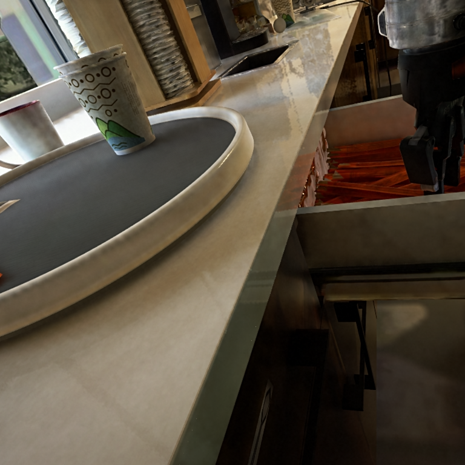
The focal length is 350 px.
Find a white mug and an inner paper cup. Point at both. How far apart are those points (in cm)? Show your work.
White mug: at (20, 131), depth ≈ 58.8 cm
Inner paper cup: at (115, 51), depth ≈ 42.5 cm
Offset in the image plane ≈ 24.2 cm
Depth offset = 58.8 - 42.5 = 16.3 cm
Distance = √(offset in the image plane² + depth offset²) = √(24.2² + 16.3²) = 29.2 cm
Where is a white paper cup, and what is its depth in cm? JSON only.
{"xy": [106, 108], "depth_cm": 44.0}
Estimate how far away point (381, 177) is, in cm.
53.3
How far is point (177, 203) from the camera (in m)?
0.281
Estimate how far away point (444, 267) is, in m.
0.393
